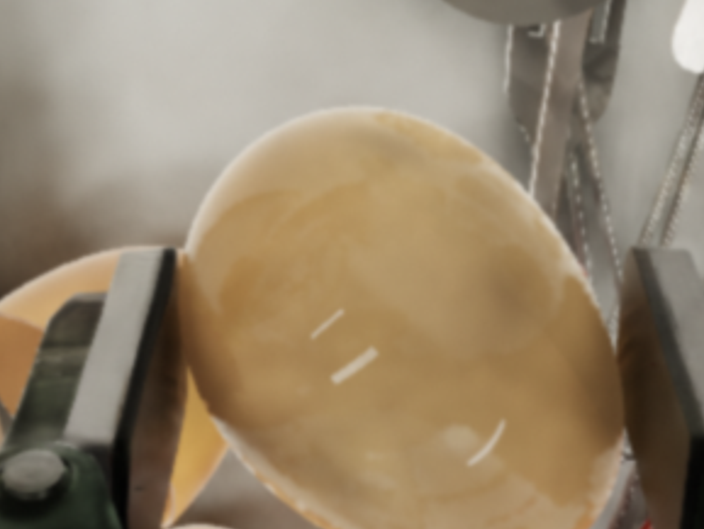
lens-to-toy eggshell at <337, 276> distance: 14.2cm
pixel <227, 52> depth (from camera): 22.4cm
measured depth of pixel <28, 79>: 22.1cm
